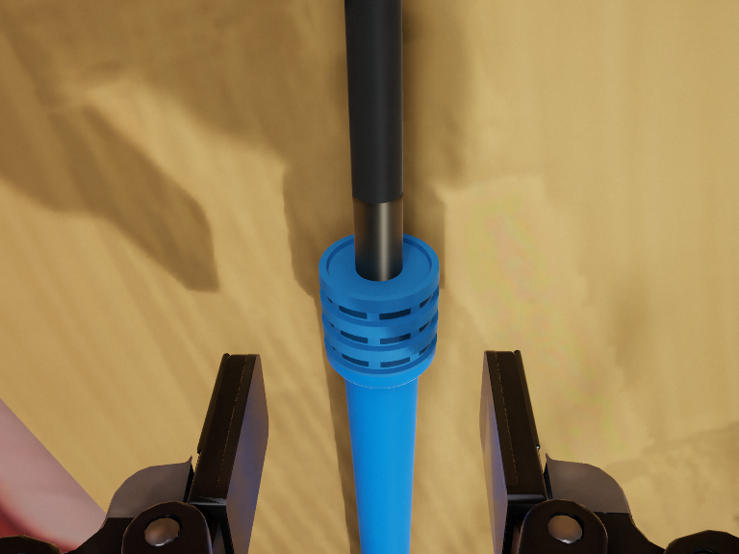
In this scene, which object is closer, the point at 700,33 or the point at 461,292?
the point at 700,33

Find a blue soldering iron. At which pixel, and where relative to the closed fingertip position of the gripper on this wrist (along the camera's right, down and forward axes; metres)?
(385,365), offset (0.002, -0.004, -0.002)

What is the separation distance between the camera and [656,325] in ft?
0.562

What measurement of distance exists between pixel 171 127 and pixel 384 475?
3.57 inches

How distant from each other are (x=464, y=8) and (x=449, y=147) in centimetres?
2.7

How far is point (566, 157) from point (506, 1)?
0.109ft

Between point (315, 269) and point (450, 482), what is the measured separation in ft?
0.248

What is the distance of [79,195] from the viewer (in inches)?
6.19

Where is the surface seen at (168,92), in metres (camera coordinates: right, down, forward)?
(-0.038, -0.035, 0.144)

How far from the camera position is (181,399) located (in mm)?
188

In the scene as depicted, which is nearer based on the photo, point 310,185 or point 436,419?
point 310,185

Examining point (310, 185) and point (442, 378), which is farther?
point (442, 378)

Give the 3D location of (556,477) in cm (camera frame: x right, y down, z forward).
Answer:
(3.0, 3.2, 11.9)

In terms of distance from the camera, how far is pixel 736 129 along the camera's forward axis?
5.69 inches

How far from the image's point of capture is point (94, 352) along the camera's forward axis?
0.592ft

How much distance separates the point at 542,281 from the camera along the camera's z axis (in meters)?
0.165

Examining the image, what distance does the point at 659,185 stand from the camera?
152 millimetres

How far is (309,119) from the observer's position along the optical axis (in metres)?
0.146
